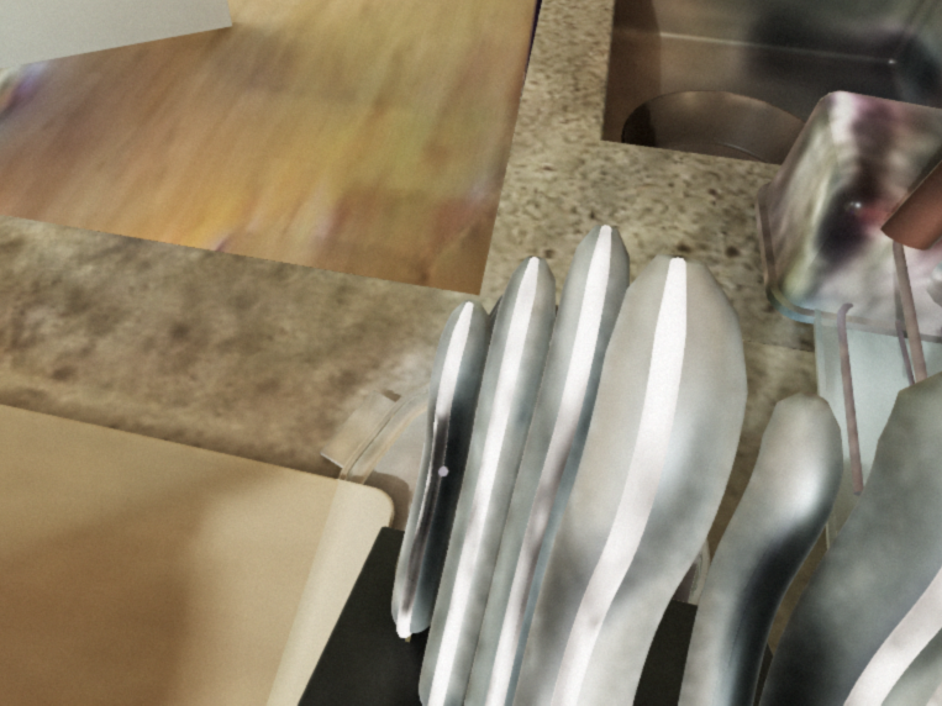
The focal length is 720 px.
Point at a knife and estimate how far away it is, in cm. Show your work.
Pixel: (654, 458)
Edge pixels: (576, 474), (715, 513)
Size in the image = sqrt((715 - 576)^2 + (513 - 474)^2) = 144 px
Real size: about 1.7 cm
Depth = focal length * real size / size in the image = 720 * 1.7 / 144 = 8.5 cm
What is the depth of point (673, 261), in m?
0.089
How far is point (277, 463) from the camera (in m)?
0.423
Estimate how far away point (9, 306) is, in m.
0.493
